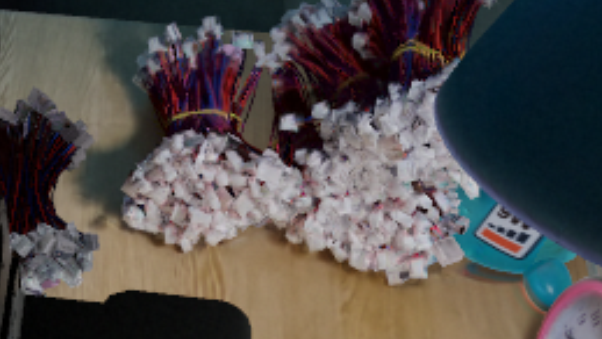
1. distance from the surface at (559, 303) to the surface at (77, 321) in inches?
14.5 in.
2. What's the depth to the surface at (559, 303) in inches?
23.9 in.
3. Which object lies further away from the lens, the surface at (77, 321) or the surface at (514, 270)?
The surface at (514, 270).
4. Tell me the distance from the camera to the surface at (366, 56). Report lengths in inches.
24.2 in.
